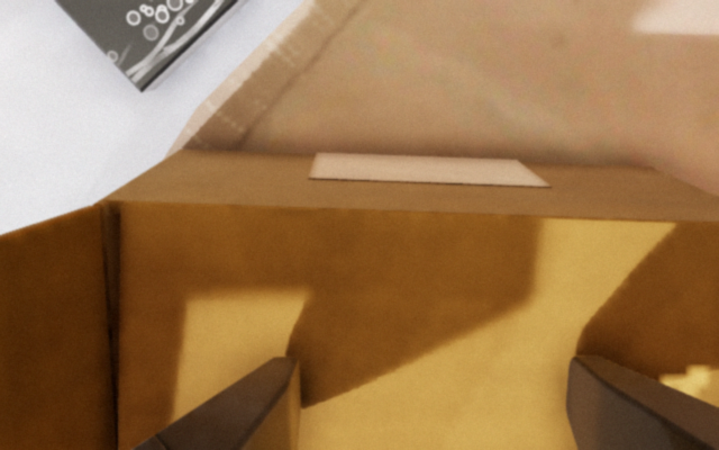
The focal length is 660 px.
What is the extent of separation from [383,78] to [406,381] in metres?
0.074

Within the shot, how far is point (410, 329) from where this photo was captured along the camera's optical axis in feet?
0.359

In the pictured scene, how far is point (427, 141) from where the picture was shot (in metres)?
0.158

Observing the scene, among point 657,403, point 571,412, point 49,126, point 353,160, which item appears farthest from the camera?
point 49,126

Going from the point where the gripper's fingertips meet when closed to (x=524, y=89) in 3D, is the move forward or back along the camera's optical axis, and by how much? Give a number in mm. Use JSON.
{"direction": "forward", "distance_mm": 46}

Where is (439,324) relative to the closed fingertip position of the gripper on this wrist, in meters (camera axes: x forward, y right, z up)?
(0.001, 0.001, 0.010)

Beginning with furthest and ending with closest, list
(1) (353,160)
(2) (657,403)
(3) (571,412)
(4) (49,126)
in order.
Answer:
(4) (49,126) → (1) (353,160) → (3) (571,412) → (2) (657,403)

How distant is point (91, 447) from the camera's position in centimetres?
10.9

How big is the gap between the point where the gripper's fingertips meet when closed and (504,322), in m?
0.016

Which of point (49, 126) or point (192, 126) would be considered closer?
point (192, 126)

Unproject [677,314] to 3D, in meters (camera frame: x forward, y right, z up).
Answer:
(0.110, 0.053, -0.015)

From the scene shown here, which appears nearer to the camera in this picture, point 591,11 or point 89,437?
point 89,437

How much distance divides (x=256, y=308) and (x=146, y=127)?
5.77 inches

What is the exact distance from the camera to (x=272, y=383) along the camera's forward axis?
0.301ft

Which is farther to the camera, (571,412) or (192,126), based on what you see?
(192,126)

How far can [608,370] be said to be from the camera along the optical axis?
0.097m

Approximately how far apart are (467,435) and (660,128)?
0.092 meters

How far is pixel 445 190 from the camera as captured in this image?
124 millimetres

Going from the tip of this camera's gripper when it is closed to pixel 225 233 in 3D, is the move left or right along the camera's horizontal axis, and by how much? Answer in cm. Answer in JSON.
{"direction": "left", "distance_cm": 3.4}

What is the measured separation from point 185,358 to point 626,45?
0.388ft

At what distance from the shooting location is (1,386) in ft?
0.292

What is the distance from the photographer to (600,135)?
6.21 inches

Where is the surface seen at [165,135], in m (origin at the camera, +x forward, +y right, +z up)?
(0.235, -0.069, 0.032)

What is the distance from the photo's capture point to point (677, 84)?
6.09 inches

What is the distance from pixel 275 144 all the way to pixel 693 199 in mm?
91

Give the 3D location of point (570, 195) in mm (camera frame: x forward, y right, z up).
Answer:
(125, 40, 6)

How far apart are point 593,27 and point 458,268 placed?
0.077 meters
